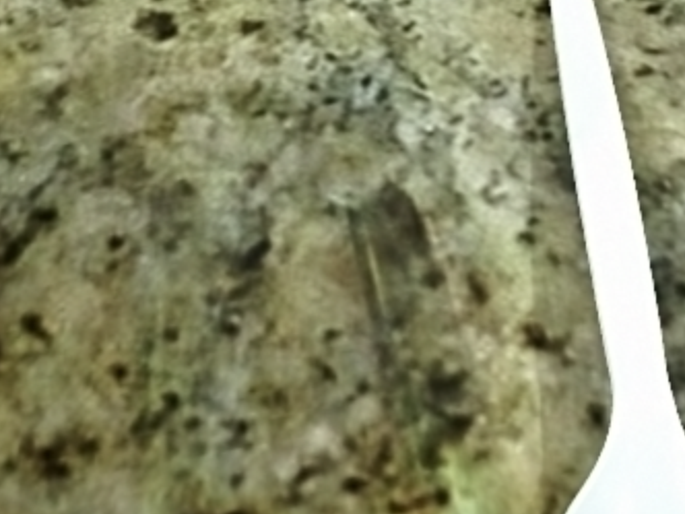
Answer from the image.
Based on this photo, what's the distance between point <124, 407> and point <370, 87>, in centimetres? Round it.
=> 9 centimetres
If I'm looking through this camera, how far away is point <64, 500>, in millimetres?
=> 187 millimetres
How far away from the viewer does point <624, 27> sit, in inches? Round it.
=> 10 inches
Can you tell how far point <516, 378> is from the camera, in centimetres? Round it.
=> 19 centimetres
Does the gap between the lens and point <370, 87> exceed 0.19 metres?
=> yes
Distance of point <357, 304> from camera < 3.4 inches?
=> no
